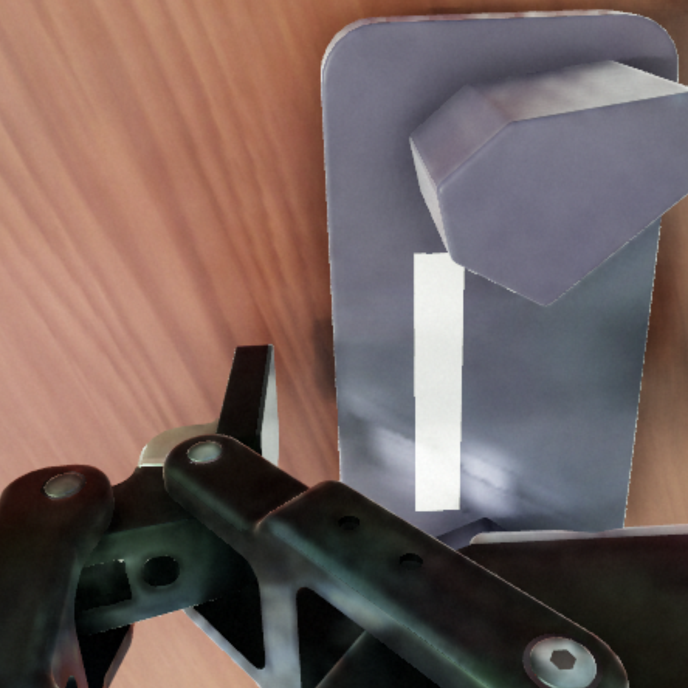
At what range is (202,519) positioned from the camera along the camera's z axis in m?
0.103

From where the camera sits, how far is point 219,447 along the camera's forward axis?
0.111m

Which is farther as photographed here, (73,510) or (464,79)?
(464,79)

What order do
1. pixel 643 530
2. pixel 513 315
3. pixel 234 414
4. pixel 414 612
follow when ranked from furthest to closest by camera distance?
pixel 513 315 > pixel 234 414 > pixel 643 530 > pixel 414 612

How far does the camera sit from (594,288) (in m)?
0.146

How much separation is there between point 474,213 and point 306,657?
60 millimetres

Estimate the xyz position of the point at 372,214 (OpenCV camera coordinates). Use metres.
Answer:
(0.005, -0.023, 0.139)

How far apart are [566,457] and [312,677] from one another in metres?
0.084

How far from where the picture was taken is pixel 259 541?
92 millimetres

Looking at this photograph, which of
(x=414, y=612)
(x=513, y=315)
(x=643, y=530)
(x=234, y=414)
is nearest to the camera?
(x=414, y=612)

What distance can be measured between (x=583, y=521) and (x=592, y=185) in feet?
0.298

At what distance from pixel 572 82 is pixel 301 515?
75 mm

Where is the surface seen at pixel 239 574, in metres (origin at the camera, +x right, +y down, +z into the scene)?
(-0.015, 0.033, 0.114)

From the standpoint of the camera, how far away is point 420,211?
0.455 ft

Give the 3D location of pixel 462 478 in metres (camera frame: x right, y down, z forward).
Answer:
(0.025, 0.028, 0.163)

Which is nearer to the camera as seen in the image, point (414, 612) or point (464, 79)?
point (414, 612)

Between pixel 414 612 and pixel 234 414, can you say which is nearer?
pixel 414 612

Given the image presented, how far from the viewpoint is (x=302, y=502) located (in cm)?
9.2

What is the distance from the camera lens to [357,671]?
3.09 inches

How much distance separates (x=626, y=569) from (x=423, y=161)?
0.204ft

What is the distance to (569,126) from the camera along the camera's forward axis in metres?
0.099

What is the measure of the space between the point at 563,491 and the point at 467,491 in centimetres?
2.0

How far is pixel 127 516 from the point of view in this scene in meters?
0.106
